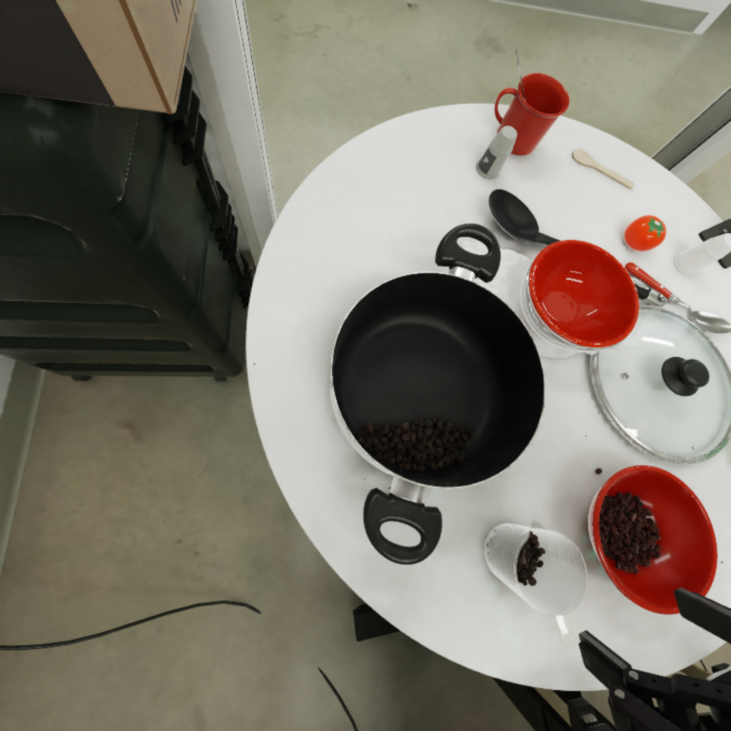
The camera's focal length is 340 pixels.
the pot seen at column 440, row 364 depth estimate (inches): 19.3
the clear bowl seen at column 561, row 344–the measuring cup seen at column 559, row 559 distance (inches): 10.5
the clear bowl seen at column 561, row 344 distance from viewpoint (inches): 18.5
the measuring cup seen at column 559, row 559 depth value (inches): 15.6
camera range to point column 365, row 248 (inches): 20.7
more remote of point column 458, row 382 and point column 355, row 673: point column 355, row 673
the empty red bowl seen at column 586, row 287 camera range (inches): 20.9
